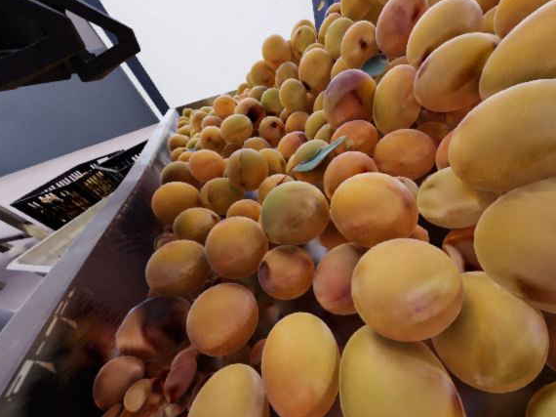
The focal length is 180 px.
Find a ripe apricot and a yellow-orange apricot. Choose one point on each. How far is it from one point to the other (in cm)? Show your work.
Ripe apricot: at (224, 251), depth ≈ 11.5 cm
Yellow-orange apricot: at (277, 45), depth ≈ 26.5 cm
Gap across the image ≈ 26.7 cm
Depth gap = 26.5 − 11.5 = 15.0 cm
Distance = √(gap across the image² + depth gap²) = √(26.7² + 15.0²) = 30.6 cm
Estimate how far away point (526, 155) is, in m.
0.066
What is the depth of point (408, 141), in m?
0.133
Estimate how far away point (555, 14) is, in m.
0.068
